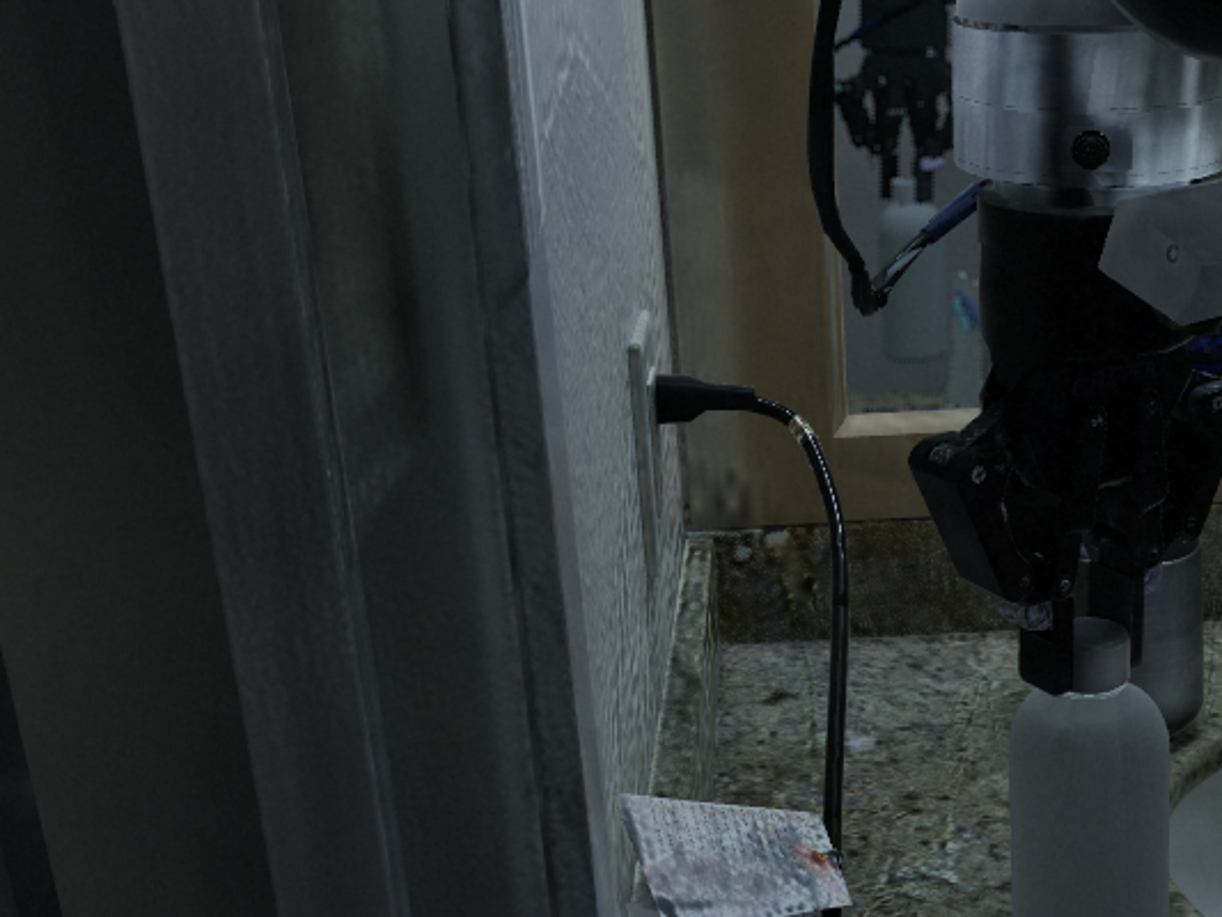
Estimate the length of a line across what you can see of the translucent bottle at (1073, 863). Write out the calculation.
Physical size ≈ 5.7 cm
Edge pixels: (1011, 863), (1168, 863)
Size in pixels = 1168 - 1011 = 157 px
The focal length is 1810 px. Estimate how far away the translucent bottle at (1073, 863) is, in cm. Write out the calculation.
Distance from the camera = focal length * physical size / size in pixels = 1810 * 5.7 / 157 = 65.7 cm
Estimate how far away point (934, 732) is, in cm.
102.9
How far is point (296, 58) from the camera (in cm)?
44.4
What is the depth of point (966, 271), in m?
1.088
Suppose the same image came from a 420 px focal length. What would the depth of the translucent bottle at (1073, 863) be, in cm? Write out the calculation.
Distance from the camera = focal length * physical size / size in pixels = 420 * 5.7 / 157 = 15.2 cm
